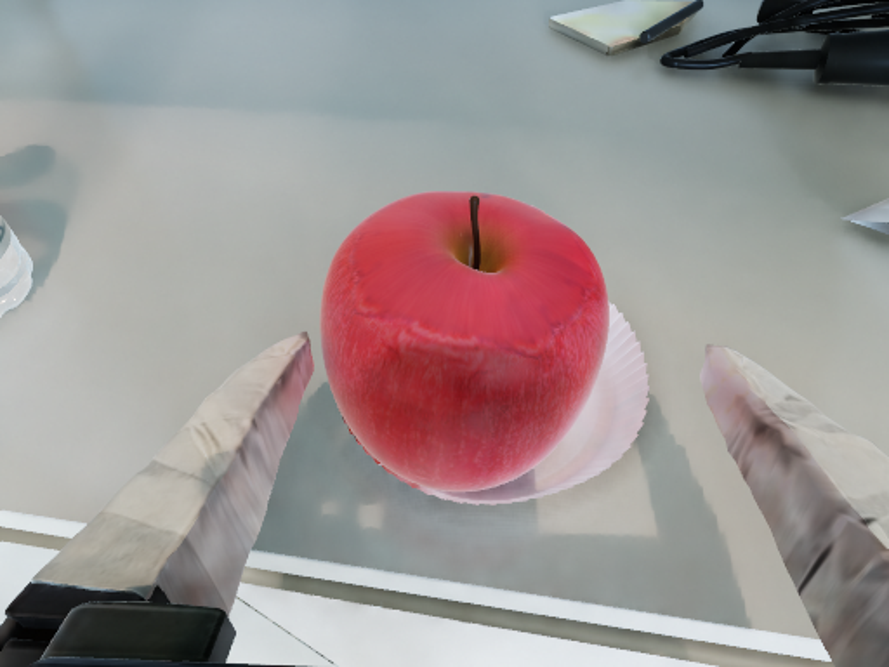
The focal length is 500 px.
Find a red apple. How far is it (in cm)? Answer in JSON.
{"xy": [507, 325], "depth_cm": 10.4}
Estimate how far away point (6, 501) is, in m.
0.16
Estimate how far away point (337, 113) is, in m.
0.32
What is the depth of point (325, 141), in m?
0.29
